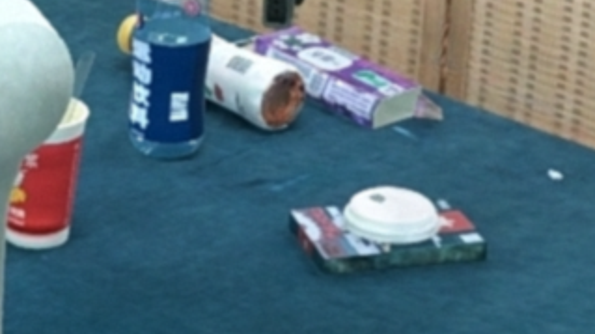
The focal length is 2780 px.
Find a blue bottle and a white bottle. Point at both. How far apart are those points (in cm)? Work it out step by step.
Blue bottle: at (161, 116), depth: about 251.3 cm
White bottle: at (250, 77), depth: about 259.6 cm
Gap in the image plane: about 8.5 cm
Depth gap = 259.6 - 251.3 = 8.3 cm
Distance = sqrt(gap in the image plane^2 + depth gap^2) = sqrt(8.5^2 + 8.3^2) = 11.9 cm
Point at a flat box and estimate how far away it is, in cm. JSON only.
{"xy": [345, 249], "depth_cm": 233.2}
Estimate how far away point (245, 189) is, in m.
2.479
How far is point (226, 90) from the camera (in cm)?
261.7
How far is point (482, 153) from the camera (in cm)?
259.5
